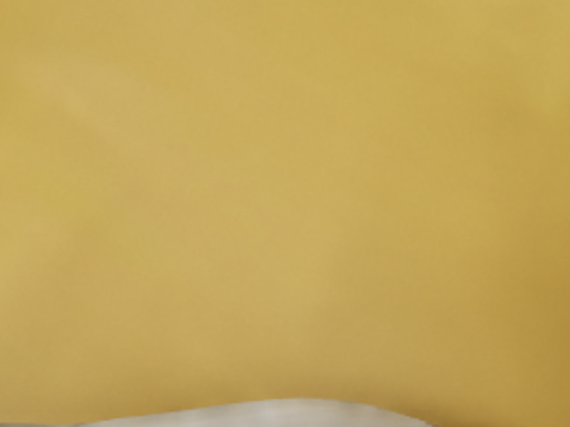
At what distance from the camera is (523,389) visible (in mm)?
206

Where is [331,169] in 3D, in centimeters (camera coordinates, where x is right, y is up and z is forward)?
(1.1, 1.0, 23.9)

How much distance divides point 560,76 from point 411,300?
6.5 cm

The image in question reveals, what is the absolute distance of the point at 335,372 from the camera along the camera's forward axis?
0.217m

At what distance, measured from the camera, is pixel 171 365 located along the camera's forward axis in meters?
0.226

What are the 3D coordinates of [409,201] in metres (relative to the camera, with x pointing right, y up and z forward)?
(0.028, 0.003, 0.231)

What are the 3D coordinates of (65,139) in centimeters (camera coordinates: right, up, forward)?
(-5.3, 1.8, 25.9)

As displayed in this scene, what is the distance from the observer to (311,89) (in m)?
0.250

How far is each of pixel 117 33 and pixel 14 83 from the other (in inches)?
1.13

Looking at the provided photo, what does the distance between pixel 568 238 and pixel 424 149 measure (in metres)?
0.039

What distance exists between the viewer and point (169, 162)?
0.819 ft

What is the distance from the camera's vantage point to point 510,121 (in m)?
0.234

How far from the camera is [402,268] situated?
22.4 cm

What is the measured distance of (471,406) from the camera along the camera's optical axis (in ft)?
0.679

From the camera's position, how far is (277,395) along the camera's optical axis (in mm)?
217
